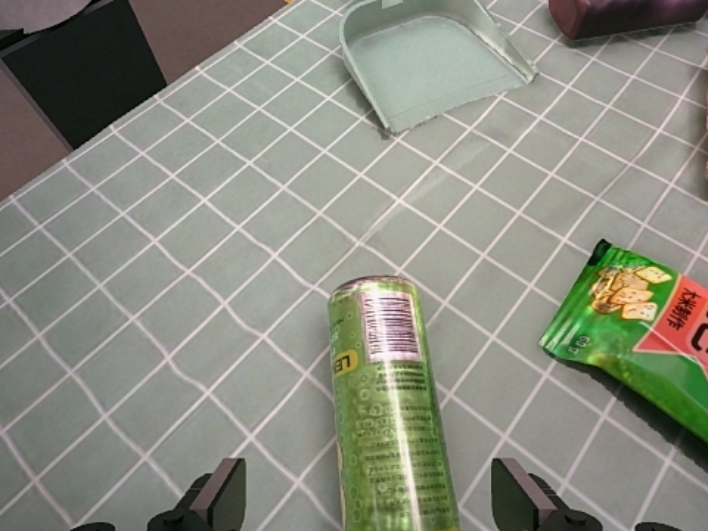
20 centimeters — is the light green dustpan at (412, 77) closer than that to the camera? Return a boolean.
false
Compute the depth of the green drink can at (375, 360) in camera coordinates. Roughly is fine.
about 24 centimeters
distance from camera to the point at (332, 111)? Roughly is fine.
about 40 centimeters
Where along the depth axis is the point at (398, 70), counting from the camera? Roughly is fine.
about 42 centimeters
For the log: distance between the light green dustpan at (412, 77) and the green drink can at (375, 360)? Roughly is fine.
about 28 centimeters
